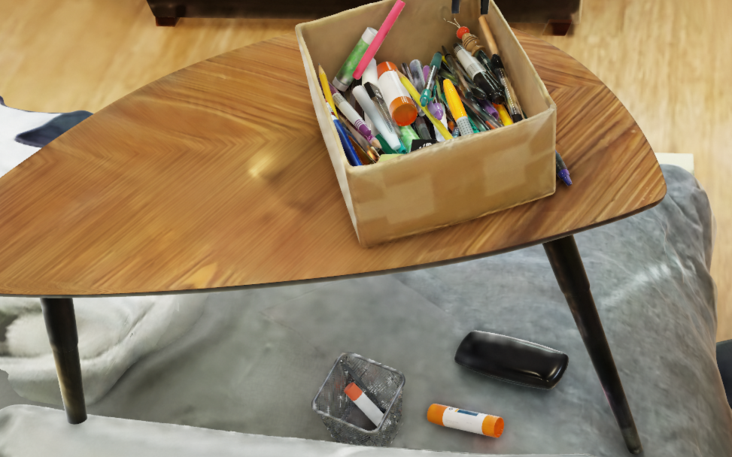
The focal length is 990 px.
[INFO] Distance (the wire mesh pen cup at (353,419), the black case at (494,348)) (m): 0.2
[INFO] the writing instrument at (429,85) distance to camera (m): 1.0
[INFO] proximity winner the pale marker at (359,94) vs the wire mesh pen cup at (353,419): pale marker
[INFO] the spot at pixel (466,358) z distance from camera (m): 1.4
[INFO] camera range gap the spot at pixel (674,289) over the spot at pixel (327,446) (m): 0.3
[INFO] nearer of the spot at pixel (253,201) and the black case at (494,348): spot at pixel (253,201)
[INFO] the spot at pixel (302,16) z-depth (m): 2.7
